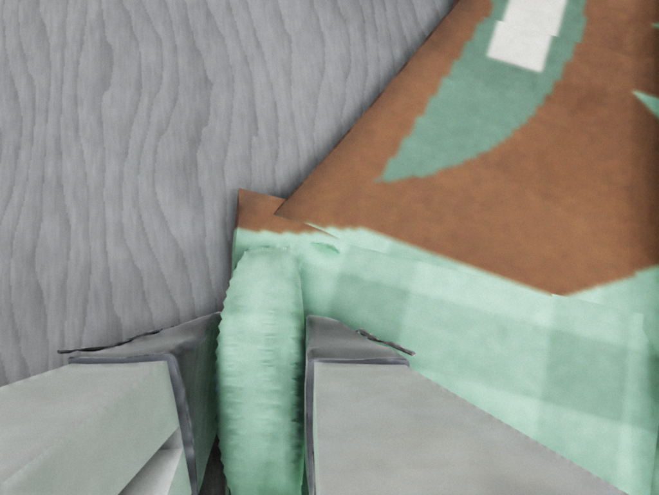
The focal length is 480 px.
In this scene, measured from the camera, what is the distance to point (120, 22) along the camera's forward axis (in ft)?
0.38

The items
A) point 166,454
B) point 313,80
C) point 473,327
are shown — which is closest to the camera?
point 166,454

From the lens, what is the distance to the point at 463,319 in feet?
0.30

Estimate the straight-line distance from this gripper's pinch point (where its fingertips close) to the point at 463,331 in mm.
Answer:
36

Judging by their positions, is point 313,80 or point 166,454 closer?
point 166,454

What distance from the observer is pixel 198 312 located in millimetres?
96

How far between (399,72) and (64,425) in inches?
3.63

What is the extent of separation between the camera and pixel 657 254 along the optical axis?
0.09 m

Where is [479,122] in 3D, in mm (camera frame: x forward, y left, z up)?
(102, -32, 26)

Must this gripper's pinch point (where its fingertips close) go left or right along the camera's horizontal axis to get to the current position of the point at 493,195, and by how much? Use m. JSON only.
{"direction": "right", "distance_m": 0.044}

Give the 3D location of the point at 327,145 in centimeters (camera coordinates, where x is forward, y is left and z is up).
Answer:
(10.5, 0.0, 2.2)

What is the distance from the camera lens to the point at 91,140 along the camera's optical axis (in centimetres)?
10.6

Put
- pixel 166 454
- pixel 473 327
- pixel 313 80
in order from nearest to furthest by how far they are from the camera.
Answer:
pixel 166 454, pixel 473 327, pixel 313 80

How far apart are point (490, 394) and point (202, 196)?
69 millimetres

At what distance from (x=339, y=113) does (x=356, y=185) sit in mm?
21

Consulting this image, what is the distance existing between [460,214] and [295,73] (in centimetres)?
5.0

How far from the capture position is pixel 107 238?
0.10 metres

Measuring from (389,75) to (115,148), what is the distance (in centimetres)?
6.3

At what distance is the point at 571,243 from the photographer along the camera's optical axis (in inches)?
3.71

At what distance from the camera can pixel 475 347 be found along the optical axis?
0.09 metres

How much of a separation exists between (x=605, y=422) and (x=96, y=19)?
0.14 metres

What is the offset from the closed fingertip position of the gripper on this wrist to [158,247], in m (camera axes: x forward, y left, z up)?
(0.012, 0.025, 0.015)

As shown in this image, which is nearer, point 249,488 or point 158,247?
point 249,488

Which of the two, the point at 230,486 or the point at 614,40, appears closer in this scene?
the point at 230,486

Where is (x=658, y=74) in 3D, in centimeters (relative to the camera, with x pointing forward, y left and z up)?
(10.5, -7.2, 3.8)

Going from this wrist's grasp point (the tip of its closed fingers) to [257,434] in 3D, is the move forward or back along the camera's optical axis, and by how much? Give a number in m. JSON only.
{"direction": "back", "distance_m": 0.020}

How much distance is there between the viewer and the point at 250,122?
10.7 cm
